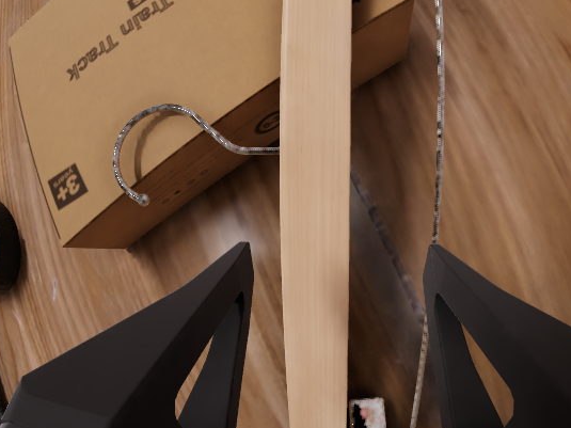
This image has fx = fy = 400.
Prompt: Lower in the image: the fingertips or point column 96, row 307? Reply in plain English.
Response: In the image, point column 96, row 307 appears lower than the fingertips.

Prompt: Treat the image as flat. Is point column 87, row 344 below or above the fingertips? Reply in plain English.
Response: In the image, point column 87, row 344 is below the fingertips.

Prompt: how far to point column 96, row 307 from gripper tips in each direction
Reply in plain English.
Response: Point column 96, row 307 is 156 mm to the left, 97 mm down and 57 mm forward.

